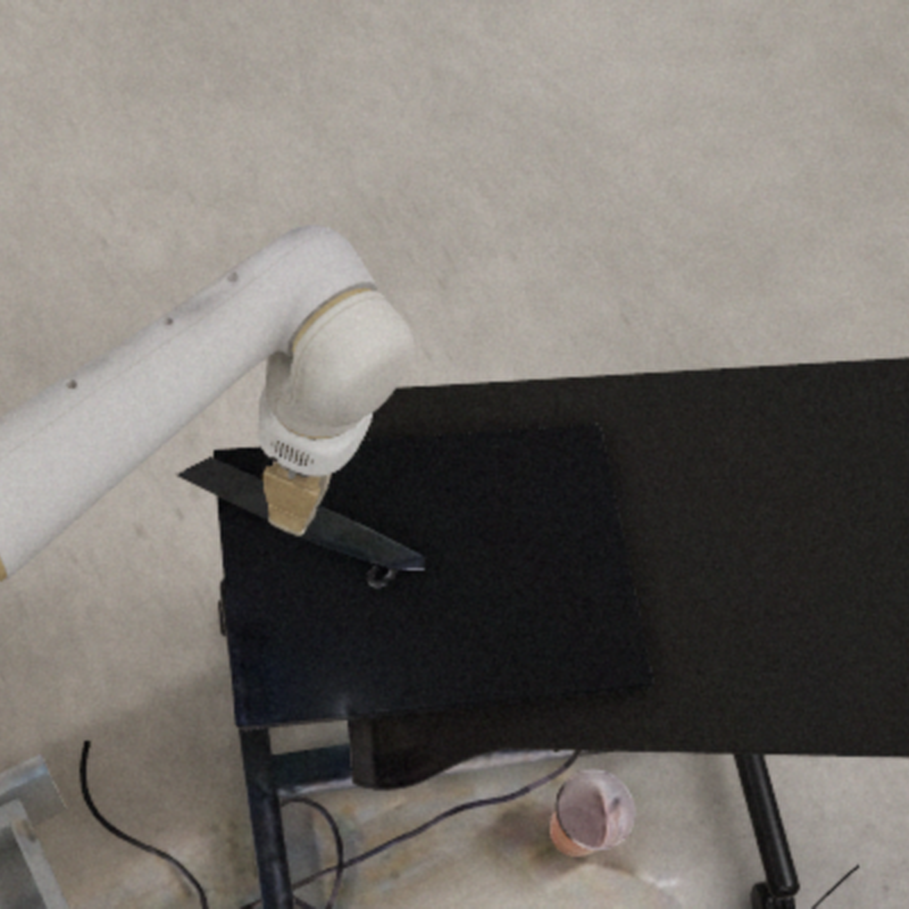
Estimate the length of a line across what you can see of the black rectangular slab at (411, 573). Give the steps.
True size ~ 35.9 cm
Opposite edges: (225, 592), (627, 553)
Size in pixels = sqrt((627 - 225)**2 + (592 - 553)**2) = 404 px
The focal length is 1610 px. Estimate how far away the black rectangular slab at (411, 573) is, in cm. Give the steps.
Depth = focal length * true size / size in pixels = 1610 * 35.9 / 404 = 143.1 cm
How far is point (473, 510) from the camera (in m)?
1.441
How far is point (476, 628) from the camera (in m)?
1.391
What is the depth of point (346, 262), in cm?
108.8
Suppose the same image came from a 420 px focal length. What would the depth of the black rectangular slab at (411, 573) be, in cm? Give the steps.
Depth = focal length * true size / size in pixels = 420 * 35.9 / 404 = 37.3 cm
